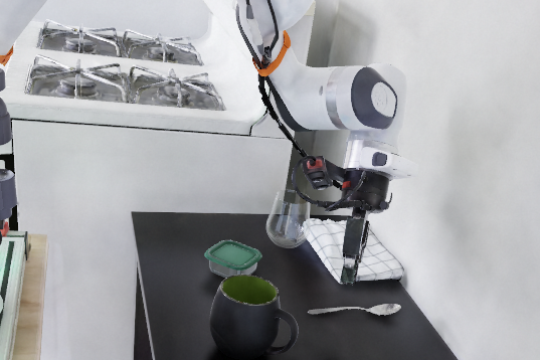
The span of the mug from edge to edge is 0.4 feet.
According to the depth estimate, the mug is 3.2 feet from the camera.
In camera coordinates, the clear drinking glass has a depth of 4.2 feet.
